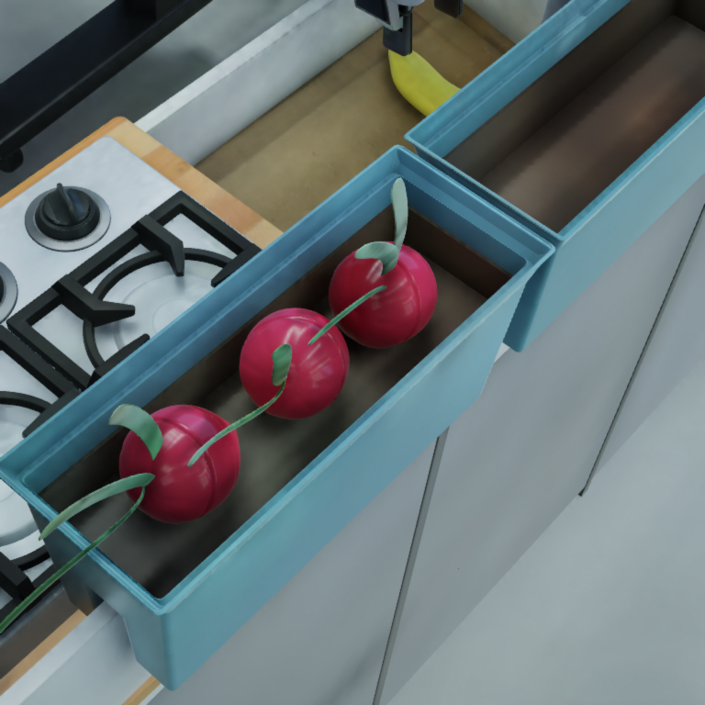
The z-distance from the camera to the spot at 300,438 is 66.3 cm.
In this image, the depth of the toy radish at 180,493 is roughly 59.8 cm.
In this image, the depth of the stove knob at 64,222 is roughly 84.5 cm.
